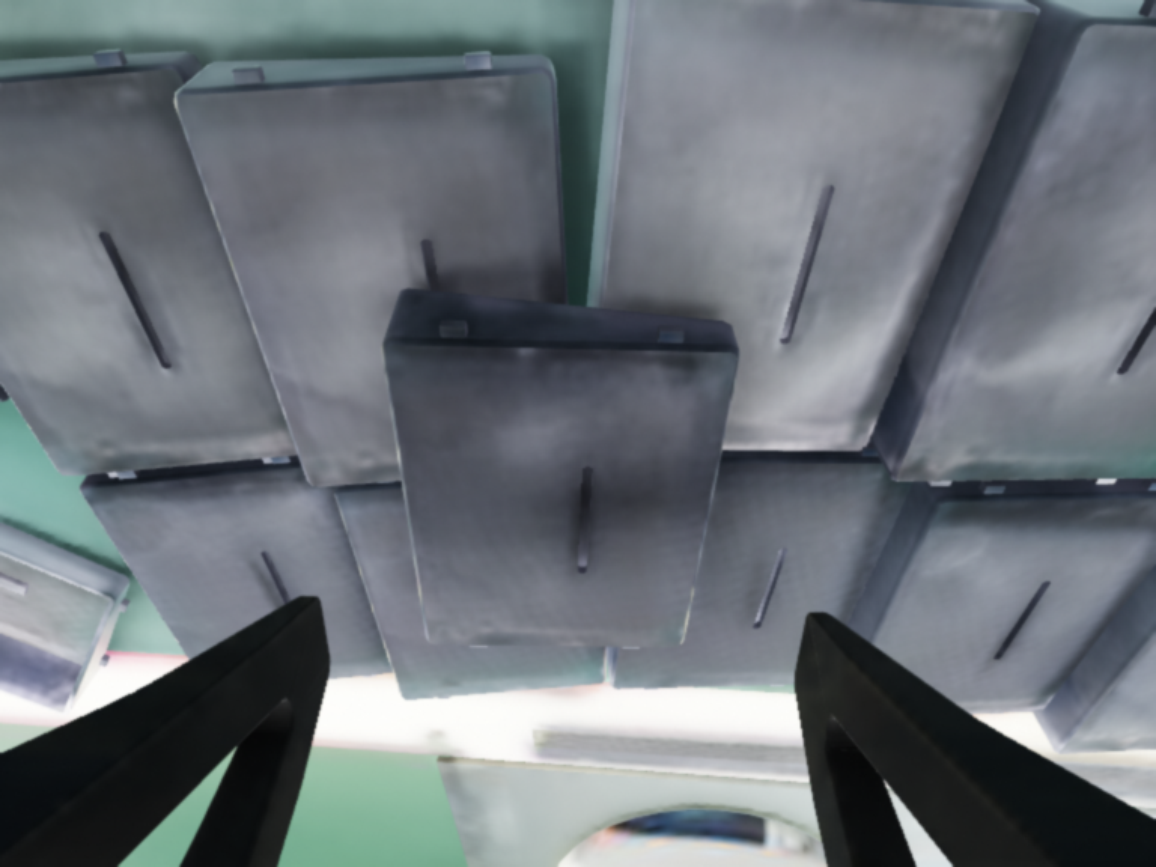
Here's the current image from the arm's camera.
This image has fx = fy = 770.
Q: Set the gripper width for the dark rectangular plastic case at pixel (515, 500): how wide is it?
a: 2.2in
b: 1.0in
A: a
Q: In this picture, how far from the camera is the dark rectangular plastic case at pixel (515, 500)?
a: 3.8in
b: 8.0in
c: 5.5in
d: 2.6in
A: c
